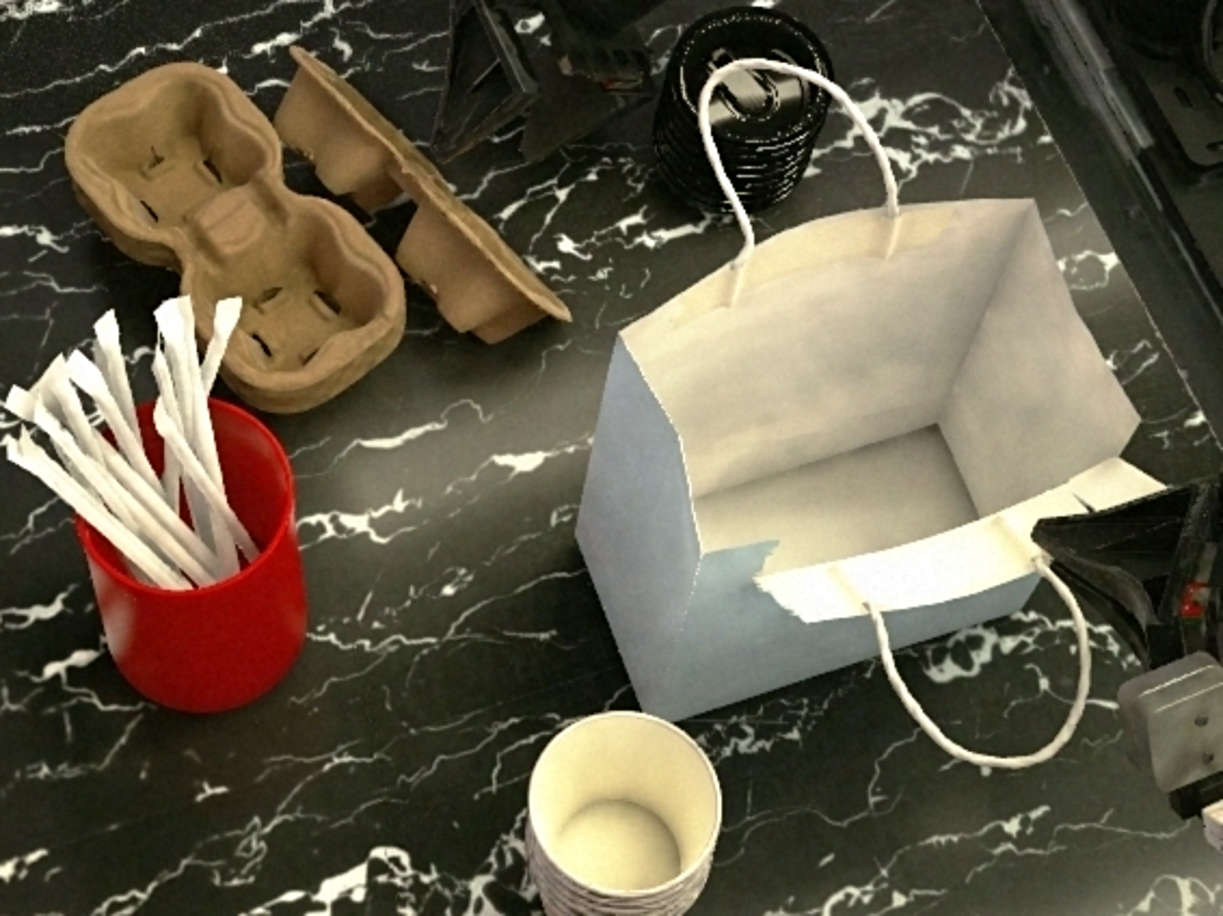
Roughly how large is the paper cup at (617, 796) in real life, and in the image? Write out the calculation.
Real size ≈ 8.7 cm
Opposite edges: (557, 736), (693, 872)
Apparent size = √((693 − 557)² + (872 − 736)²) = 192 px
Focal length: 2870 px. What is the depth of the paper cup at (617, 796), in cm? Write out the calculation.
Depth = focal length × real size / apparent size = 2870 × 8.7 / 192 = 130.0 cm
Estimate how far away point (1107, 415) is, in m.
1.296
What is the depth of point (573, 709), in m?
1.483
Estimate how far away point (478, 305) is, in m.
1.526
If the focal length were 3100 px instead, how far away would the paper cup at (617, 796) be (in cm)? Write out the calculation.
Depth = focal length × real size / apparent size = 3100 × 8.7 / 192 = 140.5 cm
